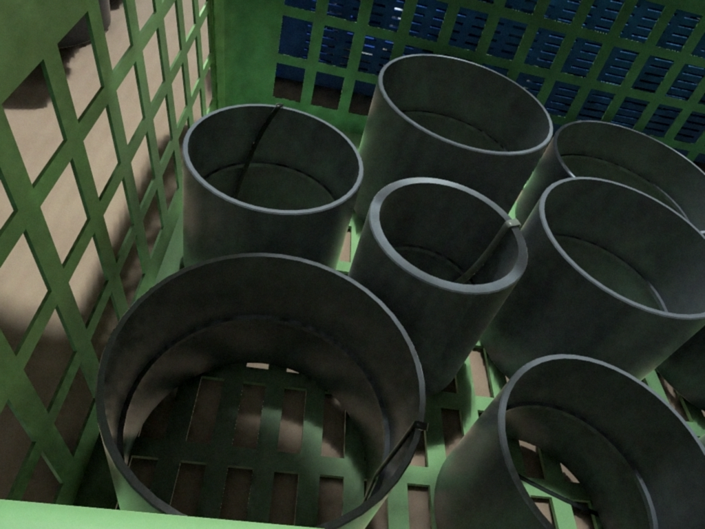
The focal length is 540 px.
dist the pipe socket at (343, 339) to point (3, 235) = 11 cm
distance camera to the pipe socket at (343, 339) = 20 cm
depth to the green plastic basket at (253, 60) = 33 cm
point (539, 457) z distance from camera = 23 cm
